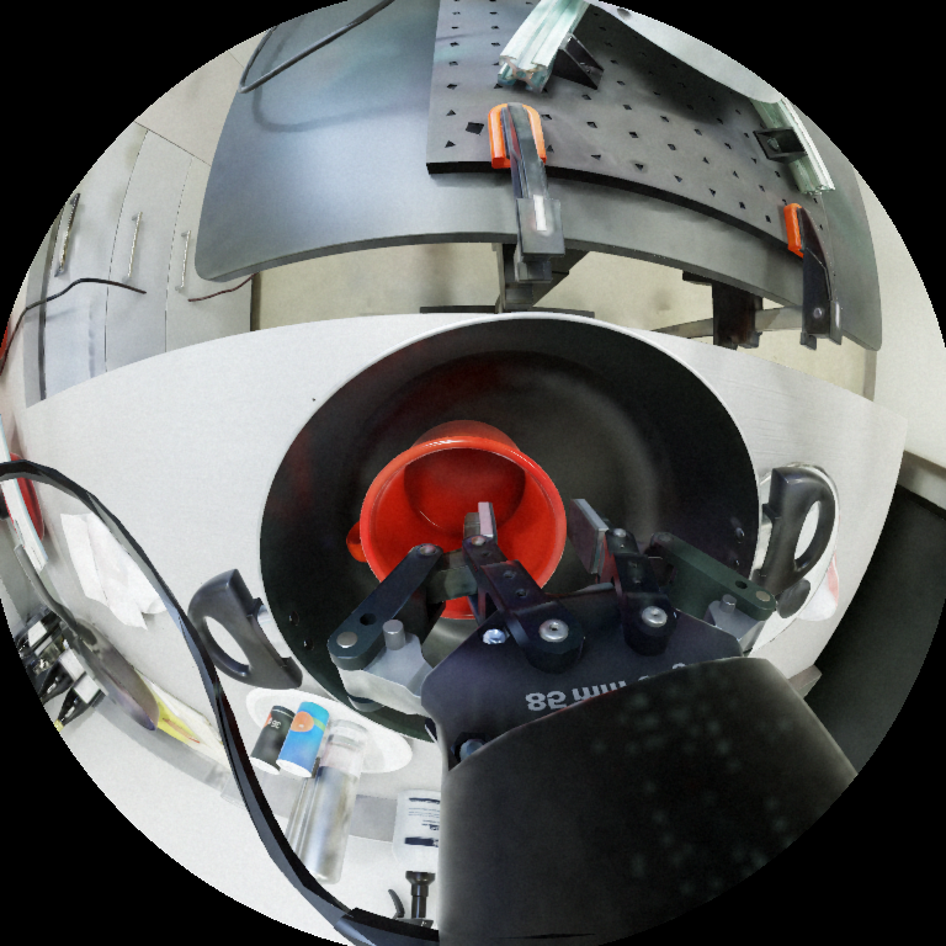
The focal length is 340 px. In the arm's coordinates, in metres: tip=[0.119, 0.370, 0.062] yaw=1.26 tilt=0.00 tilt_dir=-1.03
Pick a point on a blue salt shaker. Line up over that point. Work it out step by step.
Blue salt shaker: at (302, 727)
Where the gripper would land: (516, 483)
Error right in the picture ≈ -0.222 m
Error up in the picture ≈ -0.276 m
Picture right, in the arm's axes = (cos(yaw), sin(yaw)) = (cos(1.26), sin(1.26)) = (0.306, 0.952)
Picture up, in the arm's axes = (-sin(yaw), cos(yaw)) = (-0.952, 0.306)
Move = error right × picture right + error up × picture up = -0.222 × (0.306, 0.952) + (-0.276) × (-0.952, 0.306) = (0.195, -0.296) m
Goal = tip + move = (0.119, 0.370) + (0.195, -0.296) = (0.314, 0.074) m
Length of the move = √(0.195² + (-0.296)²) = 0.354 m
Lined up already (within 0.02 m)? 0.354 ≥ 0.02, so no
